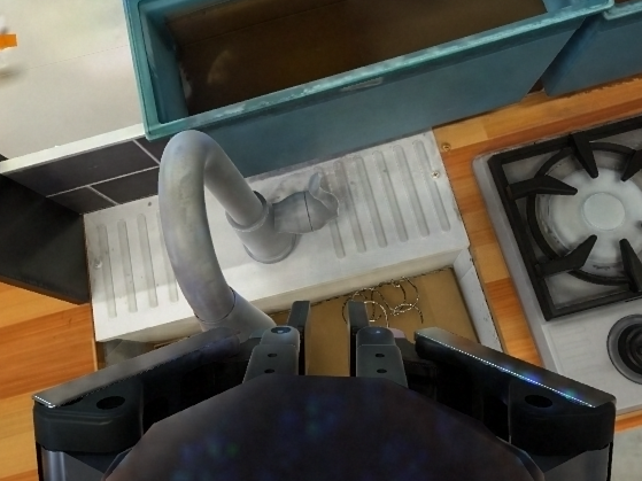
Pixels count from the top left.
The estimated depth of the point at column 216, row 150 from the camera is 24.9 cm.
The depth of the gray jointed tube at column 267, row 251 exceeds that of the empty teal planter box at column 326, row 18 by 7.5 cm.
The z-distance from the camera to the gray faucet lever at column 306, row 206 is 35.9 cm.
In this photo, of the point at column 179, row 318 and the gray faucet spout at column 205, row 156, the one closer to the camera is the gray faucet spout at column 205, row 156.
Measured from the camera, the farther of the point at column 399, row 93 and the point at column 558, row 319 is the point at column 558, row 319.
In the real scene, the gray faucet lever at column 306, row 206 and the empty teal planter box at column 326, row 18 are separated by 12.9 cm, point to point.
